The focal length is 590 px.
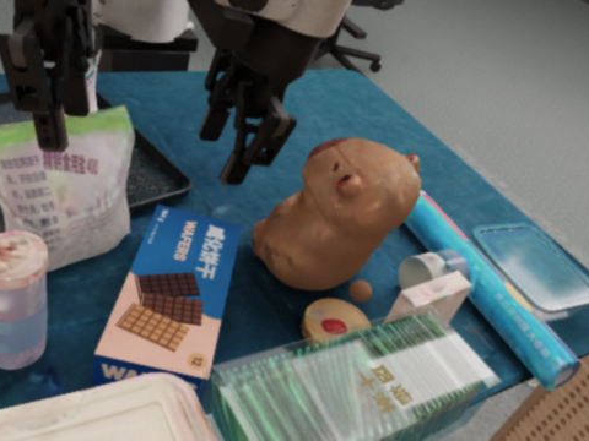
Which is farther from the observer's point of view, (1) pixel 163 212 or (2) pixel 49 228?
(1) pixel 163 212

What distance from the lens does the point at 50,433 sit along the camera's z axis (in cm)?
40.9

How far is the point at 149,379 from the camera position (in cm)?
46.9

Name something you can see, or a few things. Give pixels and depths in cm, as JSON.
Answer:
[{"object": "brown capybara figurine", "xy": [329, 232], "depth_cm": 58.7}, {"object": "blue cling film roll", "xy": [544, 366], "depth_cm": 63.2}, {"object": "clear cylindrical container", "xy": [23, 335], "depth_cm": 47.6}]

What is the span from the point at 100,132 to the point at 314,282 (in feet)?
0.890

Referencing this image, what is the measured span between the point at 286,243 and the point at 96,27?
64.7cm

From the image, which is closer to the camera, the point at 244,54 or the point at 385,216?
the point at 244,54

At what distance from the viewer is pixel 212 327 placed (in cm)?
53.8

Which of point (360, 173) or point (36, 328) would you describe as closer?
point (36, 328)

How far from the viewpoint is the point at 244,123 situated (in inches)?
20.96

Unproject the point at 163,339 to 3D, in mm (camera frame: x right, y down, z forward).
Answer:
(-115, 105, 512)

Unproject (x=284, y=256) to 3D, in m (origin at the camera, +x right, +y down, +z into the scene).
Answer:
(-0.011, 0.038, 0.620)

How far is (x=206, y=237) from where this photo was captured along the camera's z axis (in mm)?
630

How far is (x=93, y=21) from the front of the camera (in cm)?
101.5

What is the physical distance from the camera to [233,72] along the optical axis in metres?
0.537

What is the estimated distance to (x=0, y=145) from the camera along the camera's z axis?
20.90 inches

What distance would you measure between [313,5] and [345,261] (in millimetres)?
268

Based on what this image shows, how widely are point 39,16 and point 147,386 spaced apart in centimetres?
28.6
